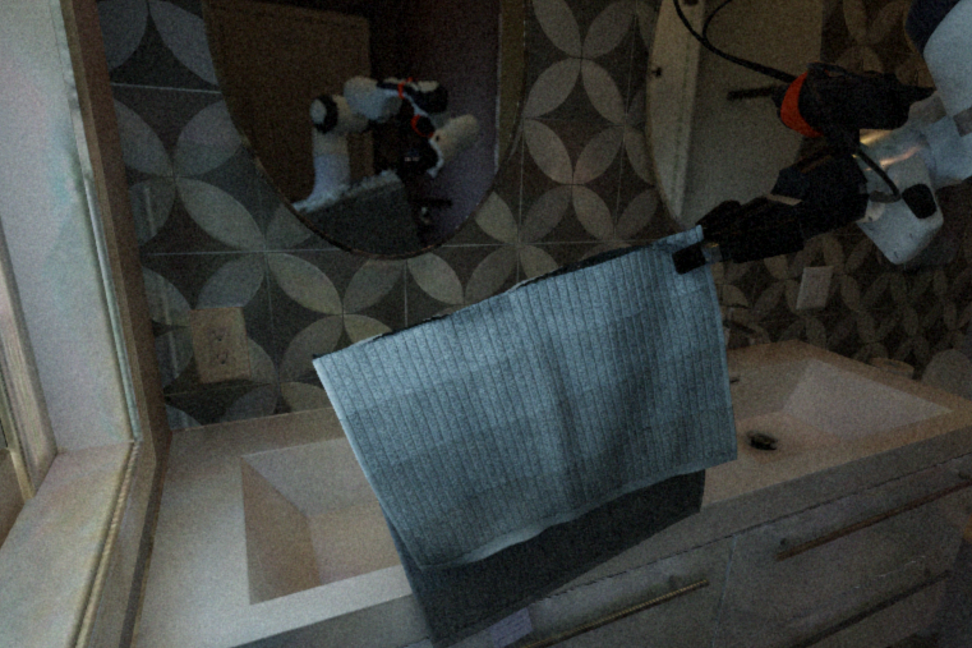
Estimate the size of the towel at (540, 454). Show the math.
Actual size ≈ 37.4 cm
Endpoints: (381, 511), (730, 387)
Size in pixels = √((730 - 381)² + (511 - 387)²) = 370 px
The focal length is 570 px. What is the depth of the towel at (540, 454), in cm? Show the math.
Distance = focal length × actual size / size in pixels = 570 × 37.4 / 370 = 57.6 cm
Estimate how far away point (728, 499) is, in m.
0.820
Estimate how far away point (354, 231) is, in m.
0.950
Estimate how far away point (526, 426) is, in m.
0.552
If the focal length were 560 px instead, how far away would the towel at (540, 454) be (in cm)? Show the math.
Distance = focal length × actual size / size in pixels = 560 × 37.4 / 370 = 56.6 cm
